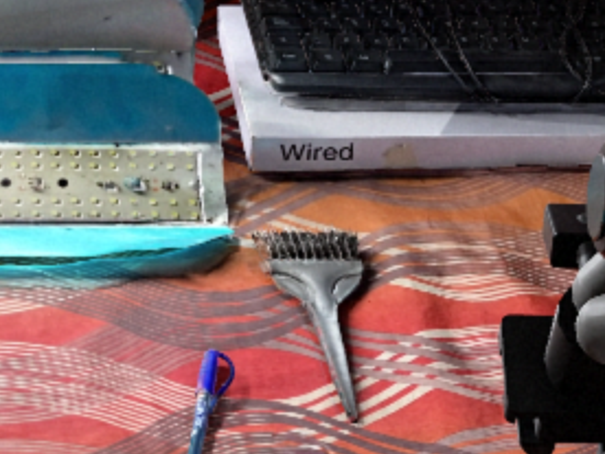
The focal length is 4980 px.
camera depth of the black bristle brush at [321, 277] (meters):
3.0
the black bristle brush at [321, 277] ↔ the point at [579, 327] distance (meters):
0.4
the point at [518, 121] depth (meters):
3.2
